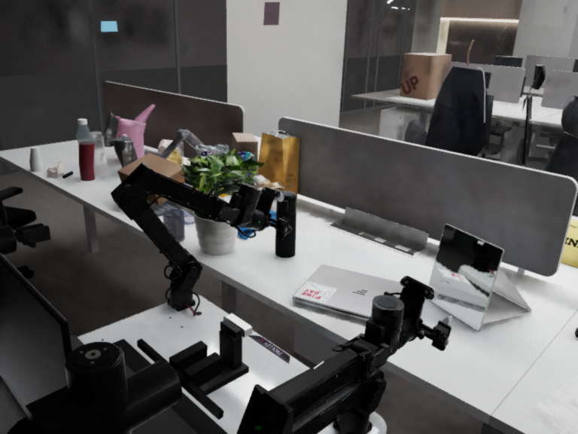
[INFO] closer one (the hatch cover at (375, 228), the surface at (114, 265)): the hatch cover at (375, 228)
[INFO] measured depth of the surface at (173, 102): 9 feet
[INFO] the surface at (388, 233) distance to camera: 6 feet
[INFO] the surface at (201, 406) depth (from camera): 3 feet
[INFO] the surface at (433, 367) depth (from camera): 4 feet
